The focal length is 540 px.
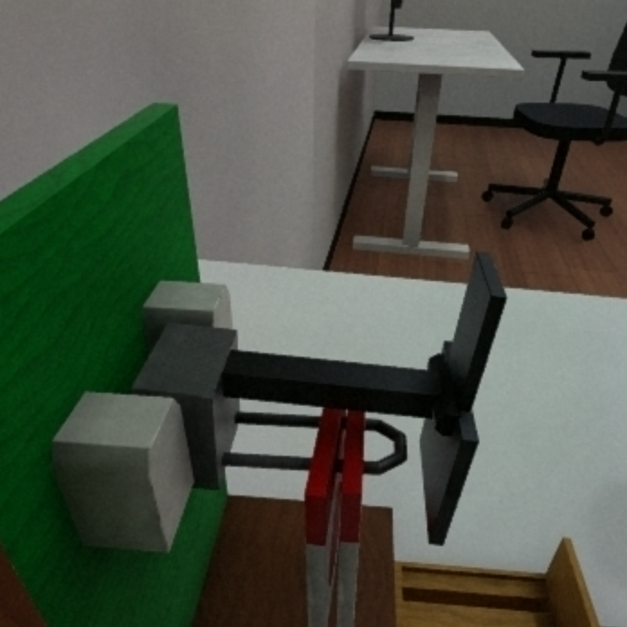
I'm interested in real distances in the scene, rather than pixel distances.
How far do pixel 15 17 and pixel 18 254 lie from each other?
0.356m

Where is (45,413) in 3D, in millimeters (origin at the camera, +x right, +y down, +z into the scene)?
(-52, 20, 104)

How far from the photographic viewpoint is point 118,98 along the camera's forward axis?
1.639 feet

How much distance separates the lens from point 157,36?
1.862ft

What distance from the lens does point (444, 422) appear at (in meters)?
0.121

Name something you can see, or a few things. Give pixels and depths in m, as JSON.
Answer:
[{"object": "display hook", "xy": [209, 375], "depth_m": 0.127}, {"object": "tomato packet", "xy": [346, 586], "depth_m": 0.141}]

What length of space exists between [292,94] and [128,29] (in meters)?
0.774

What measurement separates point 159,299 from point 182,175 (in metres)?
0.049

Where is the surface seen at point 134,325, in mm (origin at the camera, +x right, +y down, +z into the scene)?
(-48, 3, 144)

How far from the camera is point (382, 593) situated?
0.224 metres

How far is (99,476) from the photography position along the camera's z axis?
10.6cm

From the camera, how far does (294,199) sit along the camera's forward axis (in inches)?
54.15

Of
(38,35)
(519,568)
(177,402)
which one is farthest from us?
(38,35)

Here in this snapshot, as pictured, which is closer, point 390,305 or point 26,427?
point 26,427

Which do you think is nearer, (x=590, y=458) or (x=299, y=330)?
(x=590, y=458)

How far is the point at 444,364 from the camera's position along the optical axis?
0.135 metres

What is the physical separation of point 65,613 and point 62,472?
34mm

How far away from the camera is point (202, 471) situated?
0.442 feet
